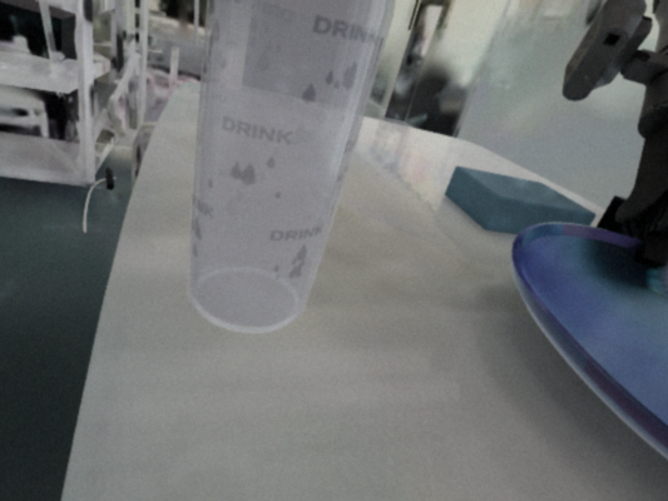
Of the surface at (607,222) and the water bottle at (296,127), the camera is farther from the surface at (607,222).
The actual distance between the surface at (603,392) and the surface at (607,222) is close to 15.1 inches.
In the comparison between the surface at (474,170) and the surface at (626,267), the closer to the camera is the surface at (626,267).
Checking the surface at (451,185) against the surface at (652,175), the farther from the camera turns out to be the surface at (451,185).
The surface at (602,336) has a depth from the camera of 9.8 inches.
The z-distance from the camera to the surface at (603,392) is 7.0 inches.
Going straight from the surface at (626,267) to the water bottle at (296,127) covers 12.7 inches.
